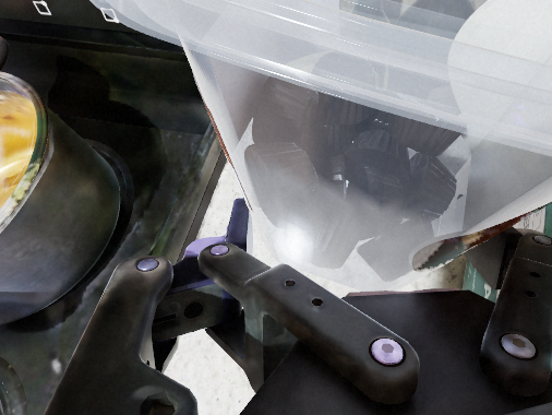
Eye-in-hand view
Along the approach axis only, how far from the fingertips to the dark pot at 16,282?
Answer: 15.4 cm
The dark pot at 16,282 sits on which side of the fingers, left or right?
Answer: left
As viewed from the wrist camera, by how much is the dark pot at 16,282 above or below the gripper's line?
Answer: down 13.3 cm
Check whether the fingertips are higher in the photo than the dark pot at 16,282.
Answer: yes
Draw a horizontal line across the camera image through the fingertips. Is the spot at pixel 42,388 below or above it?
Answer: below
